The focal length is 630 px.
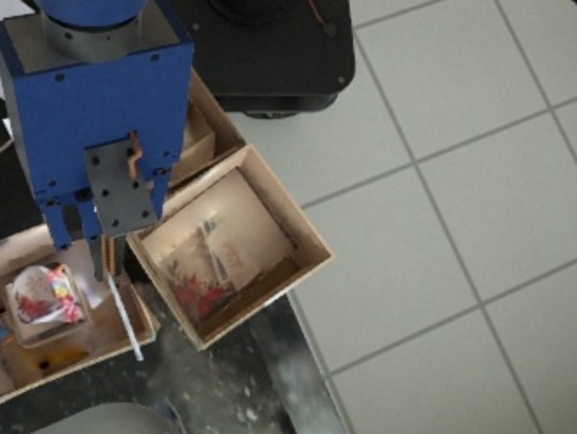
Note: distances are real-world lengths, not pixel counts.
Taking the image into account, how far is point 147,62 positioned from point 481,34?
1.826 meters

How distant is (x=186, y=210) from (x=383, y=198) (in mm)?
1173

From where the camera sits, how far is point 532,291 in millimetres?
1796

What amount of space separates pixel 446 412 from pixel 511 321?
12.10 inches

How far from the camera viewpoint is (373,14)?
6.066 feet

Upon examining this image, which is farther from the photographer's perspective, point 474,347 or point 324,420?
point 474,347

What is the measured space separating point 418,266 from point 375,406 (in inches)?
15.10

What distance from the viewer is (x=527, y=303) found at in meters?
1.784

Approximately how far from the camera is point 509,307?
5.802 ft

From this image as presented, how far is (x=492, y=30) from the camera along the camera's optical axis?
1942 mm

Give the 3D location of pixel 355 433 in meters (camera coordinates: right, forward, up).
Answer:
(0.162, 1.584, -0.537)

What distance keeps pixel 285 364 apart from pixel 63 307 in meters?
0.245

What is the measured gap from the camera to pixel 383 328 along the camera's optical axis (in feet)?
5.449

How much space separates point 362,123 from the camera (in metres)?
1.768

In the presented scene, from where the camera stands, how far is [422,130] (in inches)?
71.33

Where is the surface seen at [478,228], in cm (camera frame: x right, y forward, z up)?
(50.8, 179.3, -3.2)

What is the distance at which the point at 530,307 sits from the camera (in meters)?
1.785

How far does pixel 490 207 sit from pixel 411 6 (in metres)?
0.620

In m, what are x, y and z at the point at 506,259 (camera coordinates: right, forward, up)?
(0.582, 1.796, -0.118)
